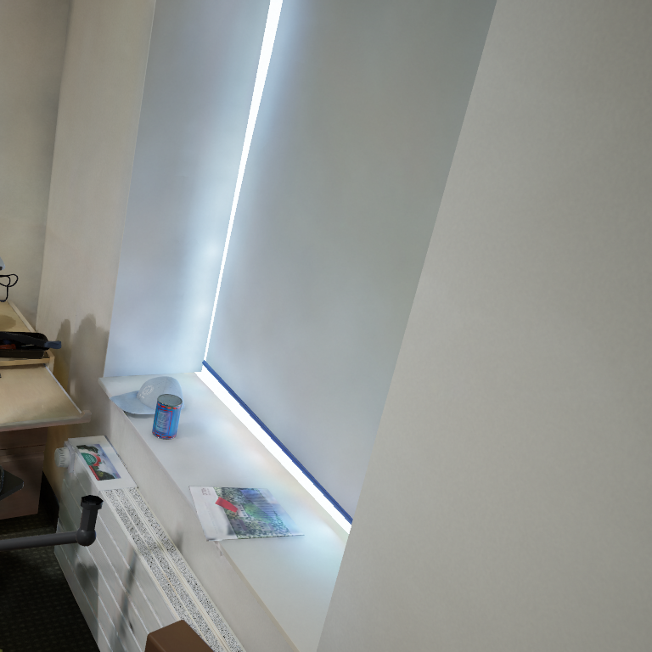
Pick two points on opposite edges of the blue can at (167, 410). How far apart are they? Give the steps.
True size ≈ 13.5 cm
Edge pixels: (163, 439), (170, 394)
Size in the image = √((170 - 163)² + (439 - 394)²) = 46 px
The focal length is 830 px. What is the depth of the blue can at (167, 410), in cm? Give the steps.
Depth = focal length · true size / size in the image = 830 · 13.5 / 46 = 243.6 cm
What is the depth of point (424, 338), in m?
1.416
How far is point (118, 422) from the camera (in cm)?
265.6
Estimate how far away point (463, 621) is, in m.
1.347
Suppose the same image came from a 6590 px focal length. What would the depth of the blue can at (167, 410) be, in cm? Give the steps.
Depth = focal length · true size / size in the image = 6590 · 13.5 / 46 = 1934.0 cm
